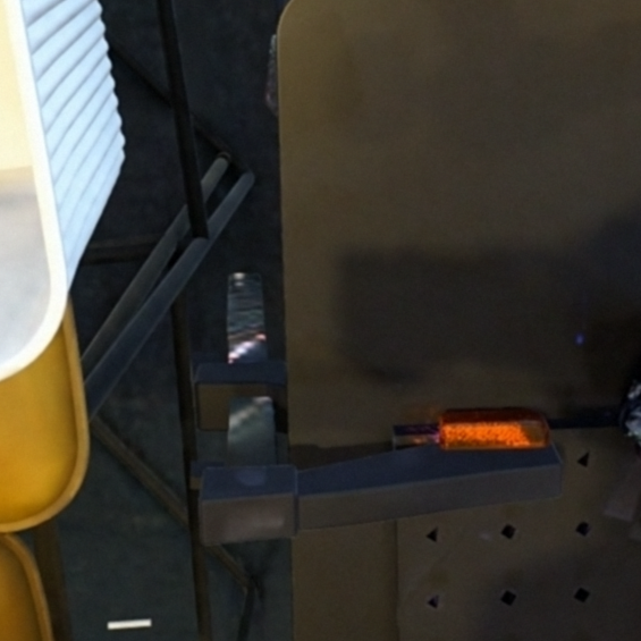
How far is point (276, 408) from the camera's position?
450mm

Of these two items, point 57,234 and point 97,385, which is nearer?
point 57,234

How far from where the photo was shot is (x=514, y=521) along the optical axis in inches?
16.08

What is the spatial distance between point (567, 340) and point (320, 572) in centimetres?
11.8

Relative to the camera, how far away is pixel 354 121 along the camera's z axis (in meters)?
0.373

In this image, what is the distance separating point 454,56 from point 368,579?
0.601 feet

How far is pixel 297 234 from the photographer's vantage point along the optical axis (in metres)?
0.384

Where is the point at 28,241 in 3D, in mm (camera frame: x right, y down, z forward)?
(-90, -25, 367)

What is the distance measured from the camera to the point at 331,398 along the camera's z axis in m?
0.402

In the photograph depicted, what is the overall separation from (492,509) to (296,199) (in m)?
0.125

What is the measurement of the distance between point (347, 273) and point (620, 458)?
0.111 meters

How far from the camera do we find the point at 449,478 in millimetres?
374

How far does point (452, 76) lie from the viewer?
14.53 inches

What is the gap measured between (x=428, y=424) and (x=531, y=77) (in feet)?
0.394

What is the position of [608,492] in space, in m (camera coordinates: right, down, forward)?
(0.097, 0.058, 0.406)

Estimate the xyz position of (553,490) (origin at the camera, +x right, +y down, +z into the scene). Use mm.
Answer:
(74, 54, 383)

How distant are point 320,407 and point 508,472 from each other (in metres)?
0.067

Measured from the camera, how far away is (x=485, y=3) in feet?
1.189

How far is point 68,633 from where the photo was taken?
0.571 m
